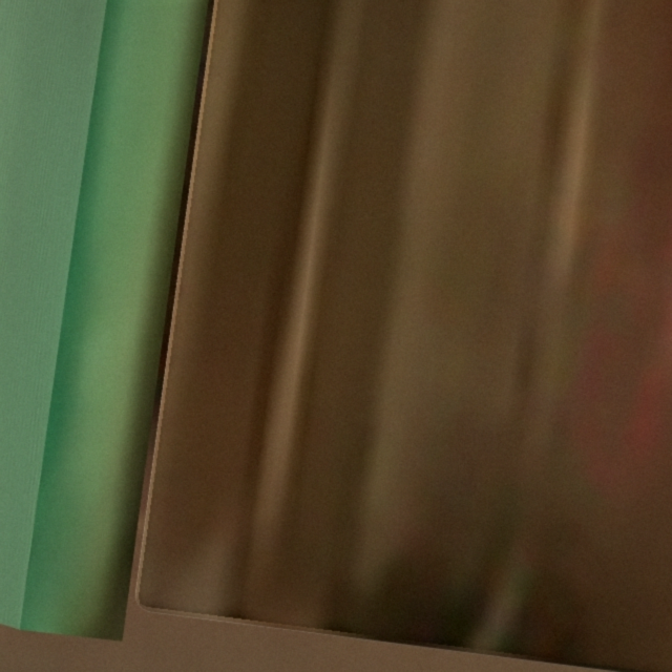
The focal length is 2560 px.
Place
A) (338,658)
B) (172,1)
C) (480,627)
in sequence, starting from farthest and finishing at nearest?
(338,658) > (172,1) > (480,627)

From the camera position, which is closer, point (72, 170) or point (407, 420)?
point (407, 420)

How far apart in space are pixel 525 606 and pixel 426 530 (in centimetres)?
2.7

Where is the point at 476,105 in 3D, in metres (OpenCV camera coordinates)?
(0.032, -0.052, 0.577)

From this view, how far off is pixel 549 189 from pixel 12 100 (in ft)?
0.689

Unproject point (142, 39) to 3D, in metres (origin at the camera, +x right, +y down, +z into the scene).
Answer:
(-0.045, -0.070, 0.600)

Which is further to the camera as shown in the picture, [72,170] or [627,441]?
[72,170]

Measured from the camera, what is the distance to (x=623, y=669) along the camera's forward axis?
1.848ft

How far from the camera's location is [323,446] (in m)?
0.571

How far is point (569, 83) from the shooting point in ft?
1.890

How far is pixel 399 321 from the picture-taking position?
0.573 m

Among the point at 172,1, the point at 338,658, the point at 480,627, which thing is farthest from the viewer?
the point at 338,658

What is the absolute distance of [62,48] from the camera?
25.69 inches

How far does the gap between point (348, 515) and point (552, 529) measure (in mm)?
45

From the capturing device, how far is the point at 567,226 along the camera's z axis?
573 mm

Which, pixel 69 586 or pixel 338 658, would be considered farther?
pixel 338 658

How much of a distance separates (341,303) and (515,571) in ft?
0.233

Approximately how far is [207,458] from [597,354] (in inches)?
3.55

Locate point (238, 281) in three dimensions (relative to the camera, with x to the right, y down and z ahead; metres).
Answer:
(-0.022, -0.012, 0.576)

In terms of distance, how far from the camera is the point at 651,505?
0.565 metres

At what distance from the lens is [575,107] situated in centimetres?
57.6

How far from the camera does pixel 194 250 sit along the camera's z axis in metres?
0.577
